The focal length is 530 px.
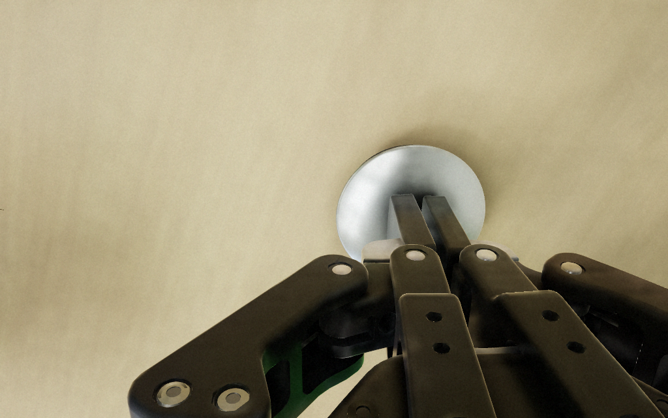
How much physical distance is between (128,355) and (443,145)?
159 mm

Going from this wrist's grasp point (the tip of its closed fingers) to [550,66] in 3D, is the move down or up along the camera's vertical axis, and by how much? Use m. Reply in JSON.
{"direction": "up", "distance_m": 0.053}

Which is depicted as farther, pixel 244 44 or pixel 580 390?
pixel 244 44

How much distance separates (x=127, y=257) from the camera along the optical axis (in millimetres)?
208

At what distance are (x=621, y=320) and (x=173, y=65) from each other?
15.1 cm

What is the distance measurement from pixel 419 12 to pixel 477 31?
2.1 centimetres

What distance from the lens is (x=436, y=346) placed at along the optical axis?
90mm

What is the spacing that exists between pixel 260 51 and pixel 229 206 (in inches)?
2.30

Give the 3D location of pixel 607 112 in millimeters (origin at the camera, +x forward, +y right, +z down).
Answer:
(188, 97, -34)

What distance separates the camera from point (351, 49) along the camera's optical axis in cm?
17.6

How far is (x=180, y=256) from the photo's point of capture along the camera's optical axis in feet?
0.685

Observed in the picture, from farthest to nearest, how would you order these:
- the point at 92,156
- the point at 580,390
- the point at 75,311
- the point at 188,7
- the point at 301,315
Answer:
the point at 75,311 → the point at 92,156 → the point at 188,7 → the point at 301,315 → the point at 580,390

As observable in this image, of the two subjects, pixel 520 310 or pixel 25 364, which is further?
pixel 25 364

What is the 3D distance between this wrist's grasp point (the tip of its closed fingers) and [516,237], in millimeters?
59

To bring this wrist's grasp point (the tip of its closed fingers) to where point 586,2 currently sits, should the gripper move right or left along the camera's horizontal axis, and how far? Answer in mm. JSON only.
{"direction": "right", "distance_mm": 56}

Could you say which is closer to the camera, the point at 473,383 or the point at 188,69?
the point at 473,383

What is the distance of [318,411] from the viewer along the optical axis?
9.69 inches

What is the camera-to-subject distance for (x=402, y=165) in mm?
168

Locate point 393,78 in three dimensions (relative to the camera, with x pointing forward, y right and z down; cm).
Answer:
(18.1, 2.0, -4.4)

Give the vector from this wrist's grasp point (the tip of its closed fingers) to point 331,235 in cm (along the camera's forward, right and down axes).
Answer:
(3.4, -2.7, 0.6)

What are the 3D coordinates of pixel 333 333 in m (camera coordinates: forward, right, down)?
(0.121, 0.000, 0.028)

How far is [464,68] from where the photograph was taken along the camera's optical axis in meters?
0.180

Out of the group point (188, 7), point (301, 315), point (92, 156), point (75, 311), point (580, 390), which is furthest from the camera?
point (75, 311)

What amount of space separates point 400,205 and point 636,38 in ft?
0.329

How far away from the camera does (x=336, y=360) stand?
0.126 metres

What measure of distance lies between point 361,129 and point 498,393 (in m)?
0.117

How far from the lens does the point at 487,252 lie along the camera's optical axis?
0.127 m
